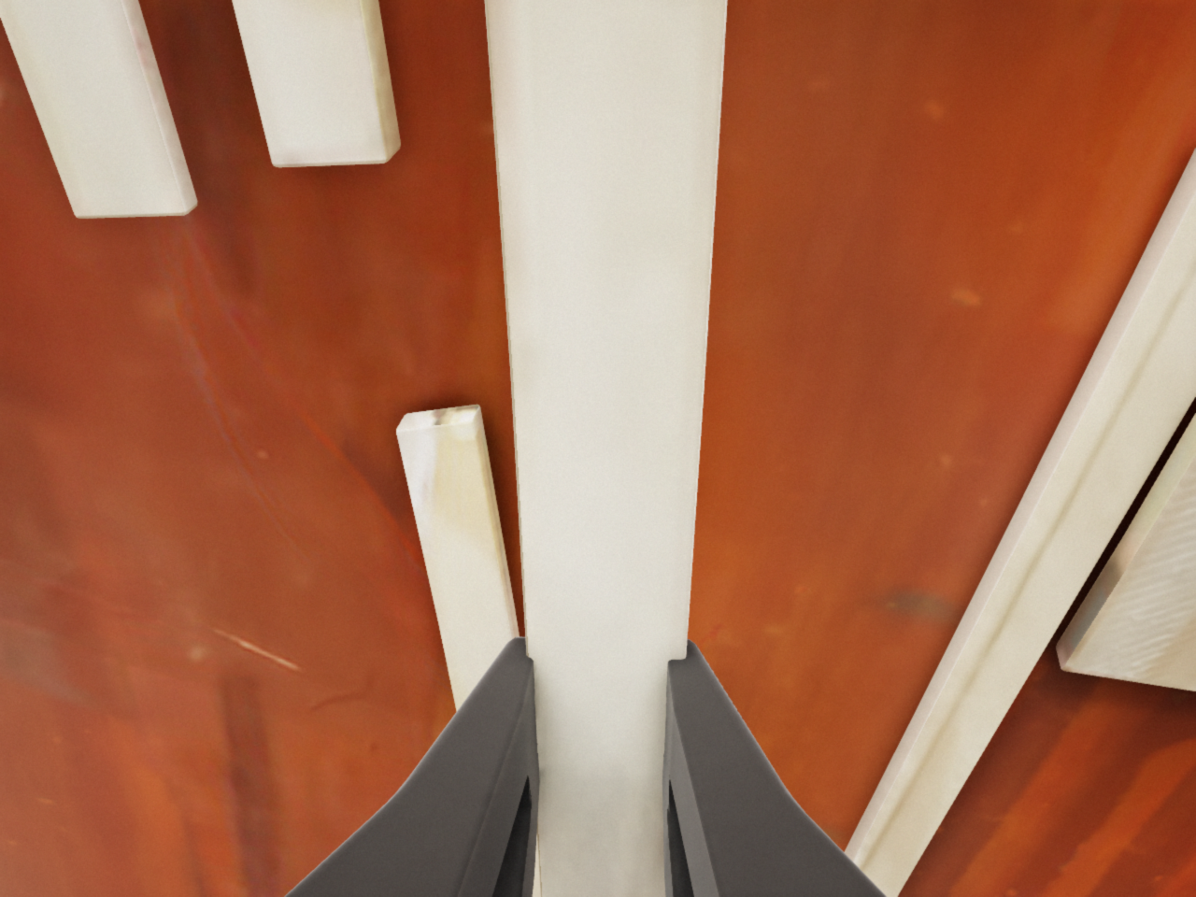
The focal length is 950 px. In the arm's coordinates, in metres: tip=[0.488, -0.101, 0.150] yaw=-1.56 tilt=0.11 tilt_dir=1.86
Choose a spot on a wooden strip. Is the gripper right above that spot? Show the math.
Wooden strip: at (1148, 356)
Spot straight below the gripper: (650, 392)
Error right in the image ≈ 0.074 m
Error up in the image ≈ 0.015 m
Image right, in the arm's axes = (cos(yaw), sin(yaw)) = (cos(-1.56), sin(-1.56)) = (0.011, -1.000)
Image up, in the arm's axes = (-sin(yaw), cos(yaw)) = (1.000, 0.011)
Move = error right × image right + error up × image up = 0.074 × (0.011, -1.000) + 0.015 × (1.000, 0.011) = (0.016, -0.074) m
Goal = tip + move = (0.488, -0.101) + (0.016, -0.074) = (0.504, -0.175) m
Distance to move = √(0.016² + (-0.074)²) = 0.076 m
Lined up (within 0.02 m)? 0.076 ≥ 0.02, so no
